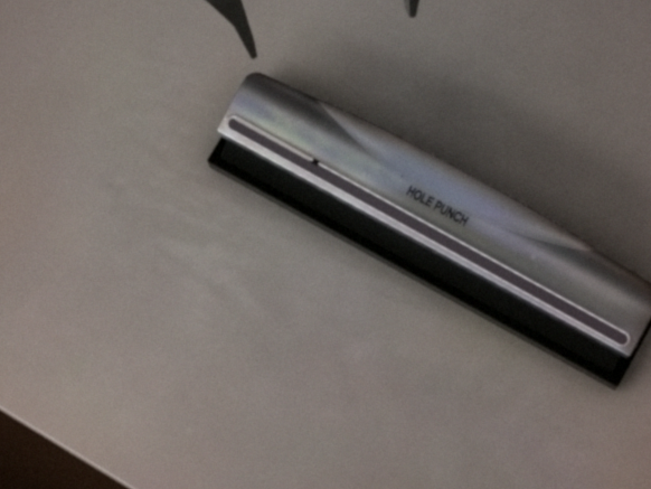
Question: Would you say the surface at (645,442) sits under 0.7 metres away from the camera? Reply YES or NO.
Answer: NO.

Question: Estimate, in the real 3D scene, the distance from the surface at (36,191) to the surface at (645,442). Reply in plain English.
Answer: Somewhere around 0.358 metres.

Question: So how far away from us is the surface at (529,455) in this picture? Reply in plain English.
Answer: It's roughly 1.073 metres from the lens.

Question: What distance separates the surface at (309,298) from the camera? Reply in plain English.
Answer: It's about 1.098 metres away.

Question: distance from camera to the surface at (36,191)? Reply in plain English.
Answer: It's 1.119 metres away.

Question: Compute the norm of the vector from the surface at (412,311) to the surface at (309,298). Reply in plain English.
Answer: That's roughly 0.056 metres.

